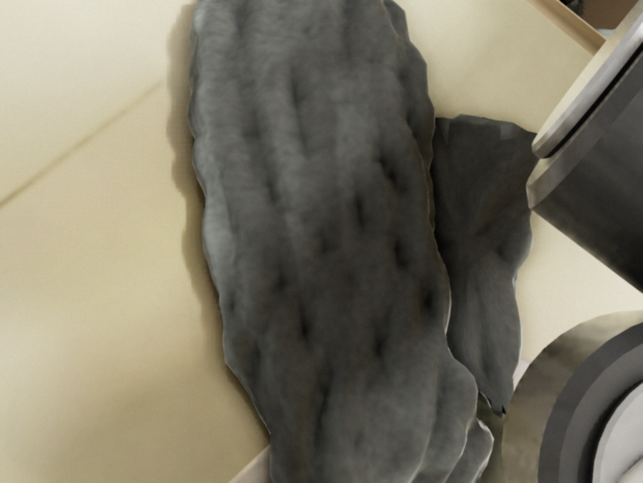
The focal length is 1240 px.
distance from camera to point (277, 463)? -> Approximately 40.5 cm.
how far apart point (277, 463) and point (454, 42) -> Around 18.5 cm.
In three-dimensional space, how far apart are point (507, 43) and point (167, 195)? -> Roughly 14.8 cm in a straight line.
